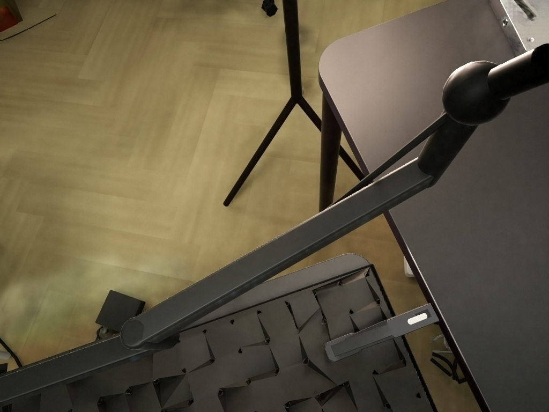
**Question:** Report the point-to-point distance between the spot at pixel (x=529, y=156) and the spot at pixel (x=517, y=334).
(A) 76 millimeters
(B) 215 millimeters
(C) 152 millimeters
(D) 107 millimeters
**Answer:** (B)

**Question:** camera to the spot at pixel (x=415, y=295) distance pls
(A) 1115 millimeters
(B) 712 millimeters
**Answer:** (A)

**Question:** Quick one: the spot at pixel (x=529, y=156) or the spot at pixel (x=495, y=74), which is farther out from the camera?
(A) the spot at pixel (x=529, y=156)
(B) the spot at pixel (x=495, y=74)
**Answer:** (A)

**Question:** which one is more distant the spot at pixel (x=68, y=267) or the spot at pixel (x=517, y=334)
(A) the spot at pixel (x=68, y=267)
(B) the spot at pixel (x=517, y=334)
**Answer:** (A)

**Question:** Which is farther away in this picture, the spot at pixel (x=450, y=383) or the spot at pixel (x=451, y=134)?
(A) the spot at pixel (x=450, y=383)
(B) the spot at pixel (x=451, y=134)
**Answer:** (A)

